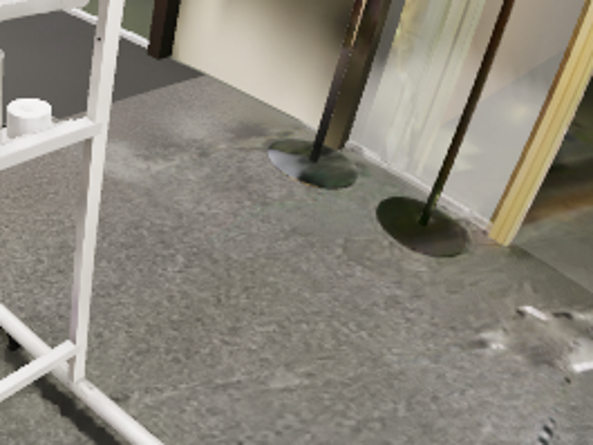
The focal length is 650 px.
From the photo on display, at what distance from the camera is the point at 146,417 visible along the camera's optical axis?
131.1 cm

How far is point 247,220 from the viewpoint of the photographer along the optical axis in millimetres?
2021

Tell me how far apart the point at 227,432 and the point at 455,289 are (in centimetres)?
97.4

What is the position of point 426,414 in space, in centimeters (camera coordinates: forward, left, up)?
(154.0, -33.1, -47.0)

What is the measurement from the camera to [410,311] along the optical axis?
6.105 ft

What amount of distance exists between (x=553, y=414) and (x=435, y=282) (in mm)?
567

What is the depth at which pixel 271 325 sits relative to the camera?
1.66 m

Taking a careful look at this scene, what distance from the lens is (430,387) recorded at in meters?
1.62

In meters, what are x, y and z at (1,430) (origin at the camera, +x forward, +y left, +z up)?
(1.168, 0.594, -0.423)

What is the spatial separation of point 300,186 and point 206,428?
1124 mm

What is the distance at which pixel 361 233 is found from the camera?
6.998ft

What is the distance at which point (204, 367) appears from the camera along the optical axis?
147.4 centimetres

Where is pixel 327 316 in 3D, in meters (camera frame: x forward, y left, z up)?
(1.746, -0.087, -0.254)

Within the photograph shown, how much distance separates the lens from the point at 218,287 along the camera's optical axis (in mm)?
1723

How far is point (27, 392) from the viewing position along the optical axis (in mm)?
1266
